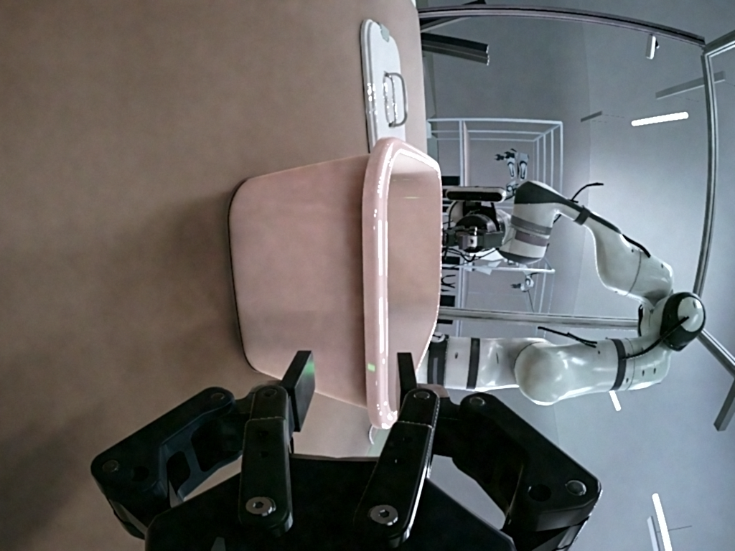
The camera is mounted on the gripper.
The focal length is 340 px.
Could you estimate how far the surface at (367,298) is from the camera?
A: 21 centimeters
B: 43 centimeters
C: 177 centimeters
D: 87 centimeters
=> A
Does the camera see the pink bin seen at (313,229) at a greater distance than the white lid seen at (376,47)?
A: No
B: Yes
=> A
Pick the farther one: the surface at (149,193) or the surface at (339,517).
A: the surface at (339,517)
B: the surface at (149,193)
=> B
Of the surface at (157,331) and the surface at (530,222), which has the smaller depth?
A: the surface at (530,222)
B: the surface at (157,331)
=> B
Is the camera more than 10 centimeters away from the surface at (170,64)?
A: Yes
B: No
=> A
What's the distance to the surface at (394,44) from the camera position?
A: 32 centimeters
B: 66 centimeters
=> B
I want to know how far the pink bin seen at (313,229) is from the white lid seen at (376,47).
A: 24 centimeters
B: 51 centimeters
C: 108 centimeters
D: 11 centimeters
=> B
